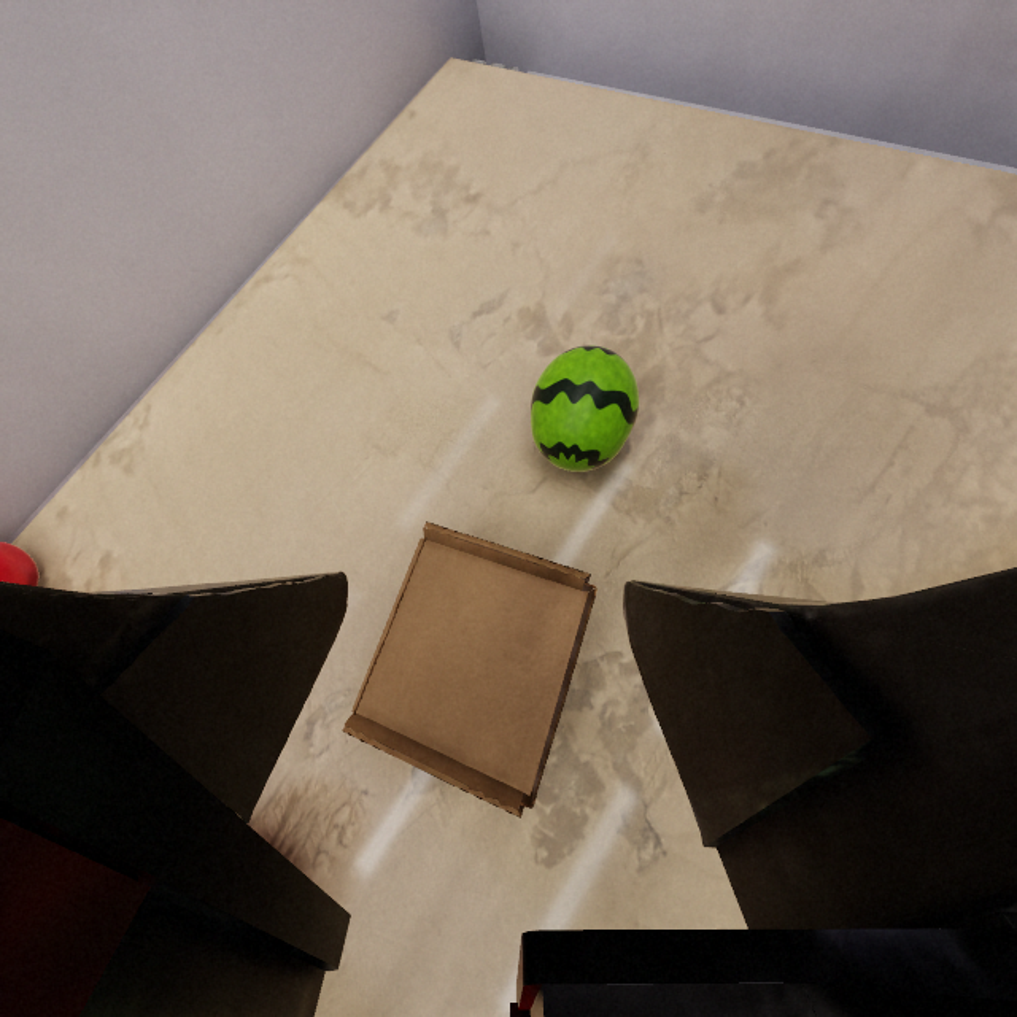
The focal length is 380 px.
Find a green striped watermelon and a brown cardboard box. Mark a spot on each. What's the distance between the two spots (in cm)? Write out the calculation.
Green striped watermelon: pixel (563, 399), depth ≈ 23.0 cm
Brown cardboard box: pixel (450, 669), depth ≈ 20.3 cm
Offset across the image ≈ 16.4 cm
Depth offset = 23.0 - 20.3 = 2.7 cm
Straight-line distance = √(offset across the image² + depth offset²) = √(16.4² + 2.7²) = 16.6 cm
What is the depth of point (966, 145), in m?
0.341
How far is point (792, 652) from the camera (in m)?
0.053
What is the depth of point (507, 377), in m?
0.320
